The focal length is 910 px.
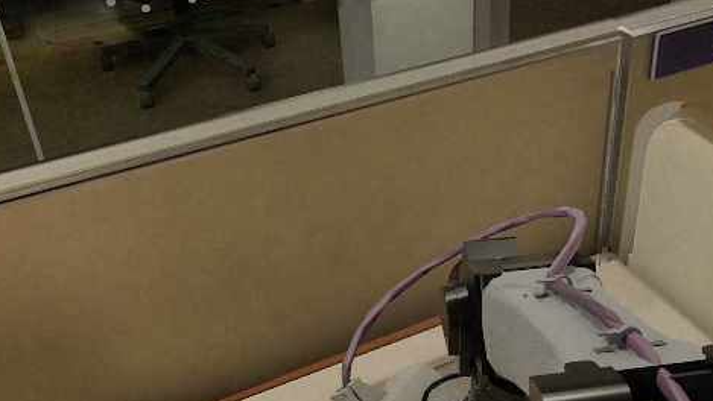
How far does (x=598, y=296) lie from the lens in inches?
16.48

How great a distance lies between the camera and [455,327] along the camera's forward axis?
1.668 ft

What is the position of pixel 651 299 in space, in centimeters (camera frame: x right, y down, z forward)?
(31.2, 10.5, 93.4)

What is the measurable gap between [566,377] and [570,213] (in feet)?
0.968

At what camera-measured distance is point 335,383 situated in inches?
34.24

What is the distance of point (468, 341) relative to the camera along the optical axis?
0.514 meters

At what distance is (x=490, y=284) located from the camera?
1.548 ft

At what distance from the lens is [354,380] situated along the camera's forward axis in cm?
64.8

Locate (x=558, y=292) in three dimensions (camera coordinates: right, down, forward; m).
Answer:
(0.094, 0.043, 0.414)

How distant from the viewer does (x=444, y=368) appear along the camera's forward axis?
34.30 inches

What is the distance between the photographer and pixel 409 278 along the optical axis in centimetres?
68.4

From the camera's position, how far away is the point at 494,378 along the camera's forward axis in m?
0.544

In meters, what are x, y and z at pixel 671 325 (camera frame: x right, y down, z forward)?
(0.321, 0.128, 0.898)
